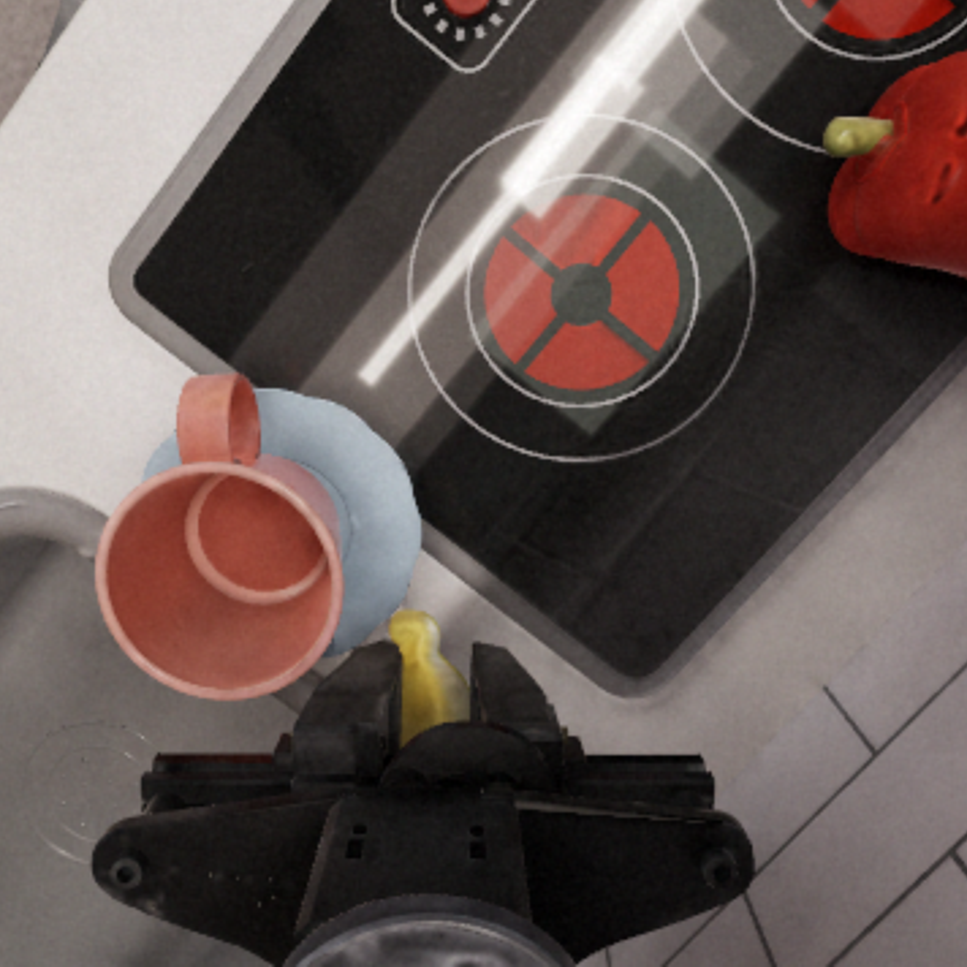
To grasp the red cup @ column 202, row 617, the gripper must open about 0.05 metres.
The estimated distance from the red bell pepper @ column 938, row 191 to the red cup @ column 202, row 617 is 0.20 metres.
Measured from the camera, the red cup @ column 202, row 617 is 0.24 metres away.
